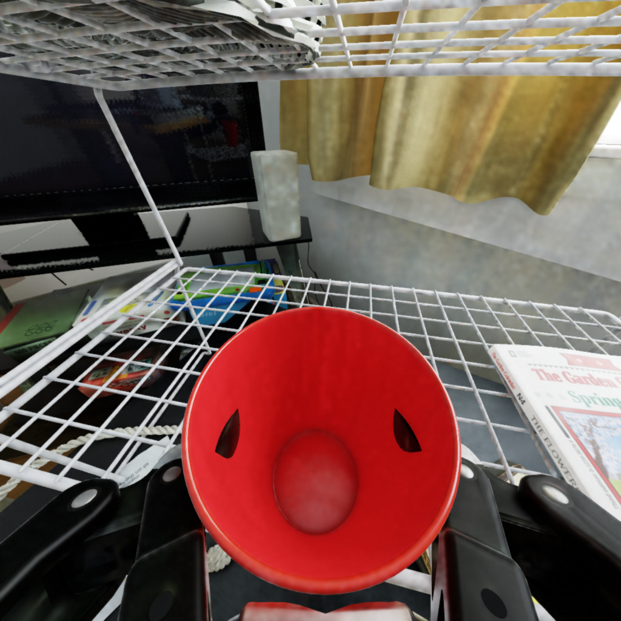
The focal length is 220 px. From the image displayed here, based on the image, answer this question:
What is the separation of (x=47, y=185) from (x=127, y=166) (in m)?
0.199

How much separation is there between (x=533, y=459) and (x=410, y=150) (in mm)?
460

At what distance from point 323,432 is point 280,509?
0.152 feet

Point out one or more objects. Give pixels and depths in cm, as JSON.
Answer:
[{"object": "red cup", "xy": [297, 370], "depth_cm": 11.4}, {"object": "white wire shelf", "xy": [42, 61], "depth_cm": 15.2}, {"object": "off-white rectangular box", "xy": [283, 224], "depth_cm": 61.1}]

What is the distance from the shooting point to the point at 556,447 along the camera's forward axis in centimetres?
13.6

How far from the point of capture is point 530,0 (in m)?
0.076

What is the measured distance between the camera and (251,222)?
0.769 meters

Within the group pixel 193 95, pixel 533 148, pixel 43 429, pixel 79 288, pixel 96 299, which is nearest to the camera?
pixel 533 148

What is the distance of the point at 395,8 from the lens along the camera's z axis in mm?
82

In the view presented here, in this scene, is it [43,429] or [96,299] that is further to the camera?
[43,429]

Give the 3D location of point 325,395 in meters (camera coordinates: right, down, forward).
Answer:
(0.009, 0.050, 0.128)

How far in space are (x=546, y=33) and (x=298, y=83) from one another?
456 millimetres

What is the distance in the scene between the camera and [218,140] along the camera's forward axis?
58.8 cm

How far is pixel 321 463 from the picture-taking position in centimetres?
13.3

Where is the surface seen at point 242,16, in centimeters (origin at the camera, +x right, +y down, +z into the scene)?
(-2.6, -11.3, 8.3)

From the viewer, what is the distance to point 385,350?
0.088 meters

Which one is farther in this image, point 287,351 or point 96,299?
point 96,299

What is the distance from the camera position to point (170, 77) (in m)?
0.191
